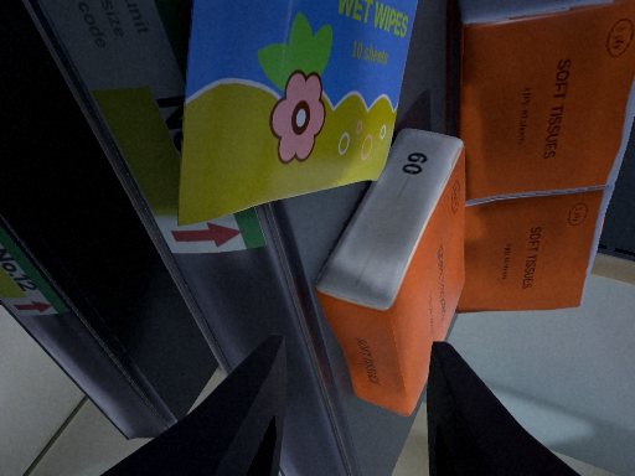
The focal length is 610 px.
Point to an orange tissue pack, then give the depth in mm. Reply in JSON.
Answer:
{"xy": [391, 288], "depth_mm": 218}

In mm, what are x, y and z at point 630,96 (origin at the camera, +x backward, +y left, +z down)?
(-294, -151, -68)

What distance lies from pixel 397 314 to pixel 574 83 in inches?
5.92

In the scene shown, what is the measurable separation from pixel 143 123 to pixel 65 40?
0.087 ft

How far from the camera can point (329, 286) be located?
224mm

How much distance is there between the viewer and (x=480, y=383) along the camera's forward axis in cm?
9.1

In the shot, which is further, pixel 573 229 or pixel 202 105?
pixel 573 229

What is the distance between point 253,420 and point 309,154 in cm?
9.5

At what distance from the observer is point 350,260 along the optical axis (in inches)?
8.97

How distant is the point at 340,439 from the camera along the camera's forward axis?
0.306 meters

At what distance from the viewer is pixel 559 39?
0.887 feet

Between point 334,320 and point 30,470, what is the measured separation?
152.5cm

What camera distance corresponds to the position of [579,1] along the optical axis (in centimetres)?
26.1

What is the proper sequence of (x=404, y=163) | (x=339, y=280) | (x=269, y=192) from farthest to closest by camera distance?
1. (x=404, y=163)
2. (x=339, y=280)
3. (x=269, y=192)

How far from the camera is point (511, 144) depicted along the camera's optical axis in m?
0.313

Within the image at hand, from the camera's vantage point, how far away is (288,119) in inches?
5.99

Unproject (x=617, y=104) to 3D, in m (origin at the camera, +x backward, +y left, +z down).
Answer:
(-0.296, -0.146, -0.065)

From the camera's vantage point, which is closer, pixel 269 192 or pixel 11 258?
pixel 269 192
